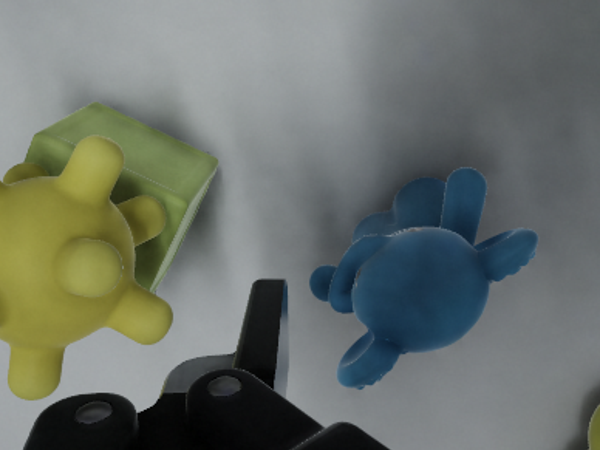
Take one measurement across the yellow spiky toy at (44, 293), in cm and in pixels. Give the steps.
Physical span ~ 7.0 cm
Endpoints: (35, 164), (52, 392)
Span in the image = sqrt((52 - 35)**2 + (392 - 164)**2) = 229 px
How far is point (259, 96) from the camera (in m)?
0.275
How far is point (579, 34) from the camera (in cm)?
26.3
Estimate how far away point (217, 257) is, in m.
0.296
